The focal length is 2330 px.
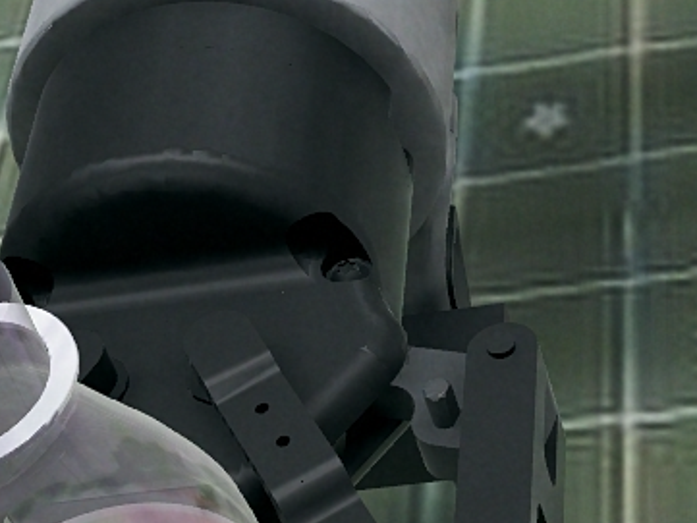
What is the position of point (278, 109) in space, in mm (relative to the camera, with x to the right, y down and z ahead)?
(-12, -27, 415)

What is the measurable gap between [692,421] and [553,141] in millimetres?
117

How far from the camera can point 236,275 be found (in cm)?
41.3

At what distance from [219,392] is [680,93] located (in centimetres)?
30.0

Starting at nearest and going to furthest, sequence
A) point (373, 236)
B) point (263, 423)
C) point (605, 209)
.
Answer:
1. point (263, 423)
2. point (373, 236)
3. point (605, 209)

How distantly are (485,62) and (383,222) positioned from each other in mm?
272

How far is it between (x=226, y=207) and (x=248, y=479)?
0.170 ft

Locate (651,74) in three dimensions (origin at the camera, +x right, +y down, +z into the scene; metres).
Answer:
(0.086, -0.053, 0.662)

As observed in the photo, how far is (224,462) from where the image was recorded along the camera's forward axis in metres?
0.382

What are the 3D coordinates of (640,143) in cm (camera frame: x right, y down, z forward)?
(8.0, -3.2, 64.2)

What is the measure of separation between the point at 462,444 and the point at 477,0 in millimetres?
356

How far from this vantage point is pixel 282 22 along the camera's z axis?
1.418ft

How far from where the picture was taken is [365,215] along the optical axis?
41.5 centimetres

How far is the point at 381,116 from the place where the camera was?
436 millimetres

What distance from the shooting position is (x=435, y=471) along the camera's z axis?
38.8 centimetres

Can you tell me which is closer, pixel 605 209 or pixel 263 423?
pixel 263 423

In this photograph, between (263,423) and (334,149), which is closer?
(263,423)

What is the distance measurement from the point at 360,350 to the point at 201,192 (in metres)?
0.040

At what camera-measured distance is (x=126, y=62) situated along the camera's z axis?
16.74 inches

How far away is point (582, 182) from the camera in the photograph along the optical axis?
0.637 metres

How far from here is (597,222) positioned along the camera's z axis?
62.3 cm

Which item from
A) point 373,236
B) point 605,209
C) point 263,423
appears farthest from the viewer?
point 605,209
